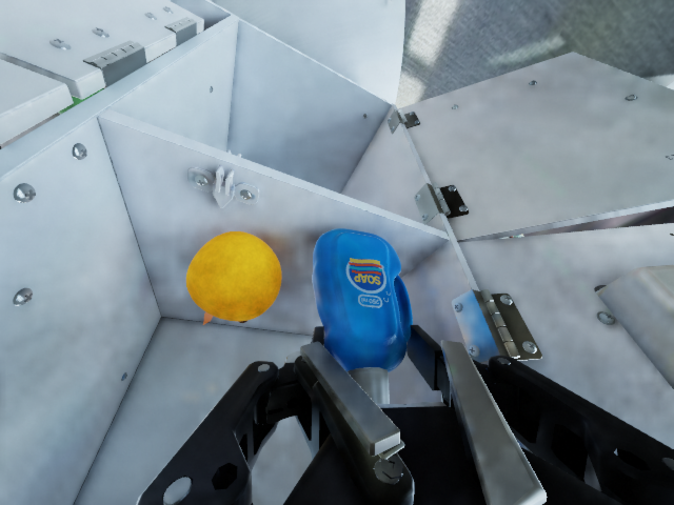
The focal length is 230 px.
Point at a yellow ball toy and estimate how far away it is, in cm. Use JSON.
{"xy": [225, 282], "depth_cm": 14.6}
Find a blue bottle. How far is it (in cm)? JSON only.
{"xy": [370, 307], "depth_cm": 13.6}
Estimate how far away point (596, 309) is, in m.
0.16
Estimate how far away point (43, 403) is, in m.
0.13
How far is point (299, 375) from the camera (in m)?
0.10
